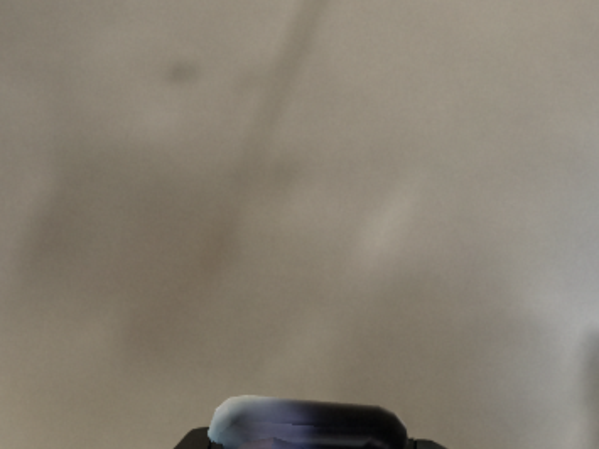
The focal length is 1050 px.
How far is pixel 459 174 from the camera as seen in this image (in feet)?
0.565

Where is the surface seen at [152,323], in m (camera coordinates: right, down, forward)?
(-0.025, 0.017, 0.179)

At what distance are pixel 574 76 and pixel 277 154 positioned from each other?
0.165 ft

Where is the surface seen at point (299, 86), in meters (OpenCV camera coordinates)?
(0.000, -0.023, 0.172)

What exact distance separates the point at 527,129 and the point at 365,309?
0.040 meters

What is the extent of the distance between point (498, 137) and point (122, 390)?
3.03 inches

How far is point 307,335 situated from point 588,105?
0.197 feet

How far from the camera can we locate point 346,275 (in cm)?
17.6

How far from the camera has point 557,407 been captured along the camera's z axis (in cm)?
17.7

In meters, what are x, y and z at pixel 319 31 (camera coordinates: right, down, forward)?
(0.003, -0.031, 0.170)

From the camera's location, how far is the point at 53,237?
0.582ft

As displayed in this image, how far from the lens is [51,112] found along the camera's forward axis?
174mm

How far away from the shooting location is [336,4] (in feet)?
0.555

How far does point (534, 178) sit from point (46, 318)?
8.6 cm

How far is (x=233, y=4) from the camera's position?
17.0 cm

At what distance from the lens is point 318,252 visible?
0.175 metres

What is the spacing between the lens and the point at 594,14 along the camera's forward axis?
0.549 feet

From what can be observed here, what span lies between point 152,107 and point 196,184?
1.5 cm
